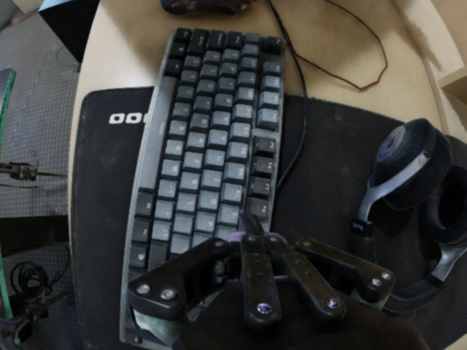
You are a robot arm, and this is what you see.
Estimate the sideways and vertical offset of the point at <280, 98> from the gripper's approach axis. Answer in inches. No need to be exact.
2 in right, 4 in up
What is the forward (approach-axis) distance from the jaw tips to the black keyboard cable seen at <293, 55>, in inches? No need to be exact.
5 in
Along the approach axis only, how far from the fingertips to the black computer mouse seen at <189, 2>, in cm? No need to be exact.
13 cm
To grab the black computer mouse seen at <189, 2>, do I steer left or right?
left
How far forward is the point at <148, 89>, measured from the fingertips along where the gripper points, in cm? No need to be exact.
11 cm
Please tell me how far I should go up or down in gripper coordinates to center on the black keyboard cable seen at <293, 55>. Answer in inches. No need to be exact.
7 in up
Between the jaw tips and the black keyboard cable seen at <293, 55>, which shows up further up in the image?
the black keyboard cable seen at <293, 55>
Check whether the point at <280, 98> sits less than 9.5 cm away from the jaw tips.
nope
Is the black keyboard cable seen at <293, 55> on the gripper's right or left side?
right
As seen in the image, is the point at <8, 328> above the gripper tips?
nope
